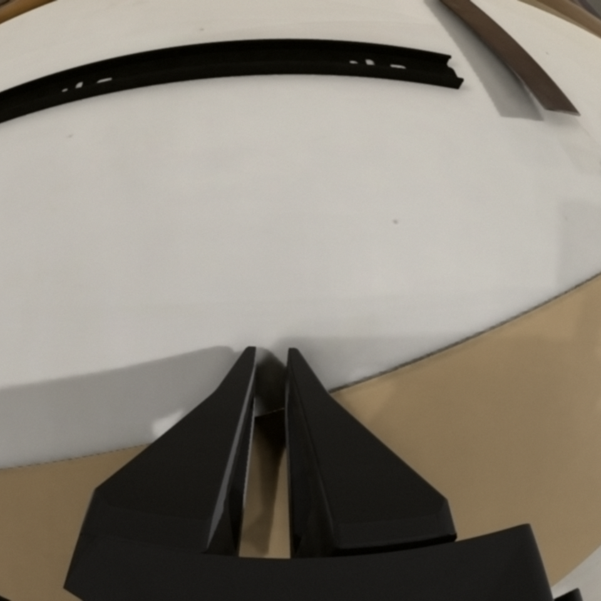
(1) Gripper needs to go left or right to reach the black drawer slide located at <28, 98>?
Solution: Left.
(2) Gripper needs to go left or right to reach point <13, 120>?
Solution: Left.
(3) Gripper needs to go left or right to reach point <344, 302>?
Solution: Right.
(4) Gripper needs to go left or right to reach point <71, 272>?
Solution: Left.
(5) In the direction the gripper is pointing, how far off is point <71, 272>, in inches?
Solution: 1.0 inches.
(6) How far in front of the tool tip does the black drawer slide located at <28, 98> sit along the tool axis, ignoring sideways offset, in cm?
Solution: 10.1 centimetres.
